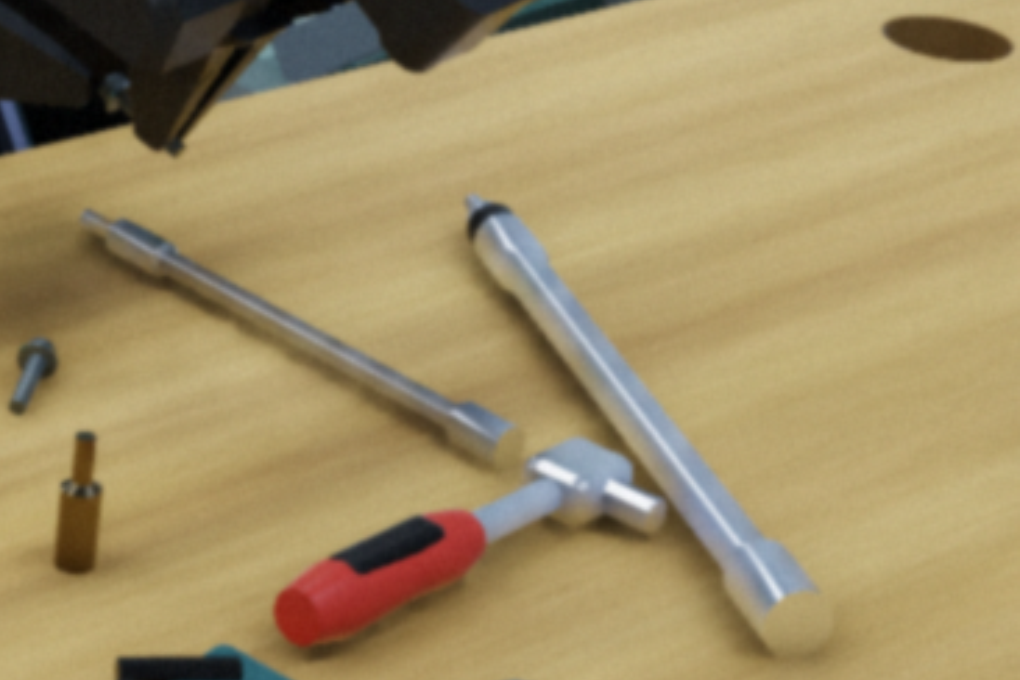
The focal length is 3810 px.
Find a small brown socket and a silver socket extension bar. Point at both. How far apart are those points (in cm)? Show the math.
Small brown socket: at (82, 539), depth ≈ 106.2 cm
Silver socket extension bar: at (461, 427), depth ≈ 115.4 cm
Gap in the image plane ≈ 11.5 cm
Depth gap = 115.4 − 106.2 = 9.2 cm
Straight-line distance = √(gap in the image plane² + depth gap²) = √(11.5² + 9.2²) = 14.7 cm
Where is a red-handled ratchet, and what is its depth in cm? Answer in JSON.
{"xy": [413, 558], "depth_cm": 105.2}
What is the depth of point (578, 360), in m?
1.198
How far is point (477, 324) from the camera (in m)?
1.247
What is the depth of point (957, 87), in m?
1.498
